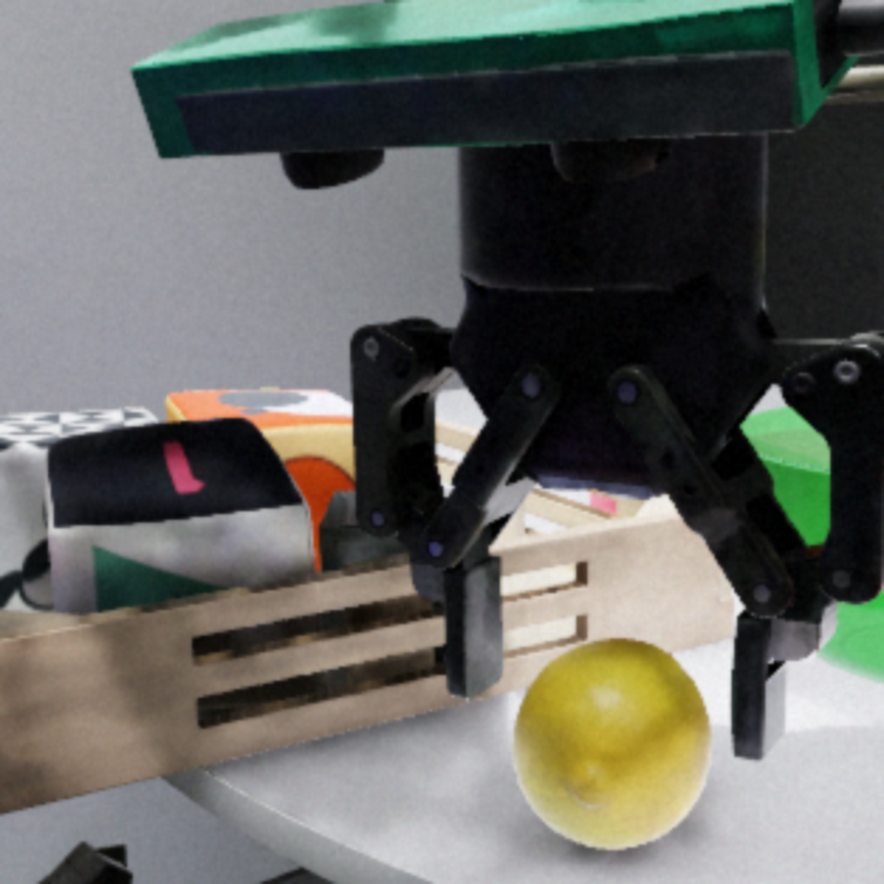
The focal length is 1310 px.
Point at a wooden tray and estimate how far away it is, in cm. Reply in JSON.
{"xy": [117, 727], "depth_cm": 39.0}
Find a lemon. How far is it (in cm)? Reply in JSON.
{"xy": [602, 744], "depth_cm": 32.5}
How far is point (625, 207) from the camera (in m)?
0.285
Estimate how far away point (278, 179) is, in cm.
158.0
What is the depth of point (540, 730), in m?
0.335
